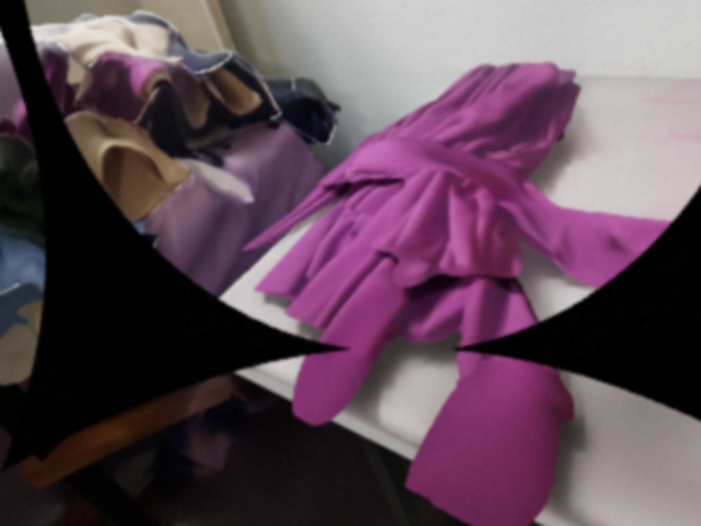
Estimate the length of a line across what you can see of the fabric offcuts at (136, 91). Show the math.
Physical span ≈ 7.2 cm
Edges: (136, 125), (138, 53)
Span in pixels = √((138 − 136)² + (125 − 53)²) = 72 px
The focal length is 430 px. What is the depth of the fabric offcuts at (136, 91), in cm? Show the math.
Distance = focal length × physical span / span in pixels = 430 × 7.2 / 72 = 43.0 cm
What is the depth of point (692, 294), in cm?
1.6
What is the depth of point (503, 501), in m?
0.207
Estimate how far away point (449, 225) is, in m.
0.341
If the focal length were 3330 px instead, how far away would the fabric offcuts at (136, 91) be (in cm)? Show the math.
Distance = focal length × physical span / span in pixels = 3330 × 7.2 / 72 = 333.0 cm
